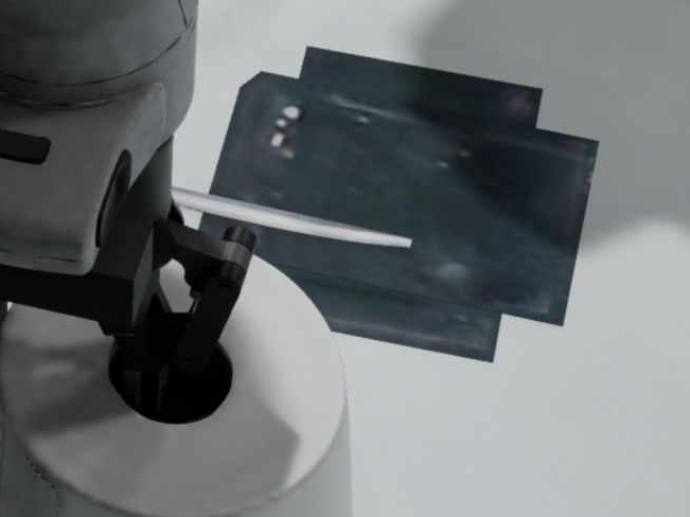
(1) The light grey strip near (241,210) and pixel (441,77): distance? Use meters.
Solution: 0.12 m
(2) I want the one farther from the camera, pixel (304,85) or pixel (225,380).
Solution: pixel (304,85)
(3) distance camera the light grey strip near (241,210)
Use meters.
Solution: 1.59 m
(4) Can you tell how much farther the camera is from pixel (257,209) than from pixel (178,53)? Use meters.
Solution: 0.38 m
